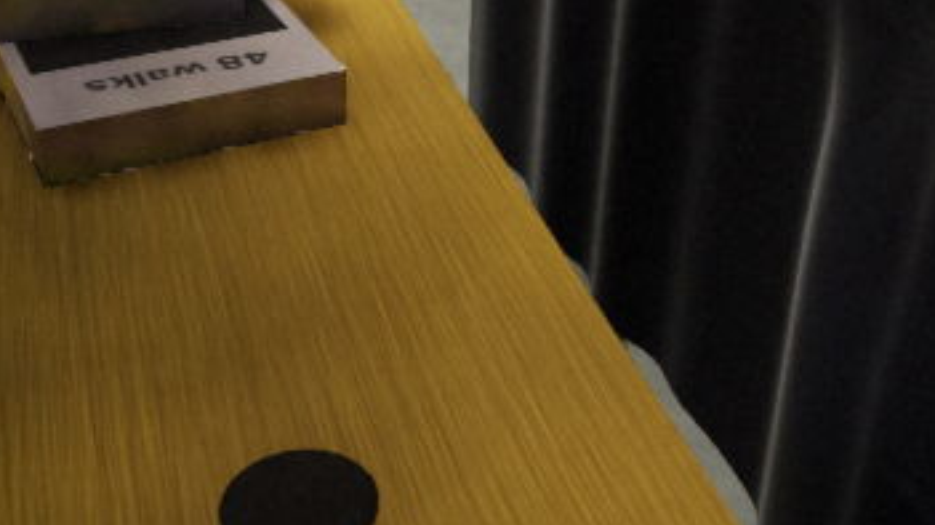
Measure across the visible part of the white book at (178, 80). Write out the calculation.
Real size ≈ 17.4 cm
Edge pixels: (19, 128), (316, 39)
Apparent size = sqrt((316 - 19)^2 + (128 - 39)^2) = 310 px
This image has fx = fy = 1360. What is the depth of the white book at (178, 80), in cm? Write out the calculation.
Distance = focal length * real size / apparent size = 1360 * 17.4 / 310 = 76.3 cm
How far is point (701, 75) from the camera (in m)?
1.551
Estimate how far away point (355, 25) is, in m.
0.921
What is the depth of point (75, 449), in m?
0.548
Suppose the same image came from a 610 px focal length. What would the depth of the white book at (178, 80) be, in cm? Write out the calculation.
Distance = focal length * real size / apparent size = 610 * 17.4 / 310 = 34.2 cm
